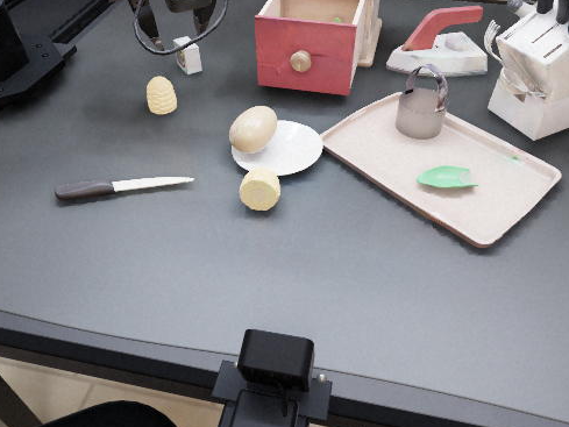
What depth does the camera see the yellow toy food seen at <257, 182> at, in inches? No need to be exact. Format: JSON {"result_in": 17}
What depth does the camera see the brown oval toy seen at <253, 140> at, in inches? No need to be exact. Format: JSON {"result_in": 19}
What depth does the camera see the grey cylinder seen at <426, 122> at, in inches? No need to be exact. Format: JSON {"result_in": 21}
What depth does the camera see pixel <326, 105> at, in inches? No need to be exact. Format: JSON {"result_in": 24}
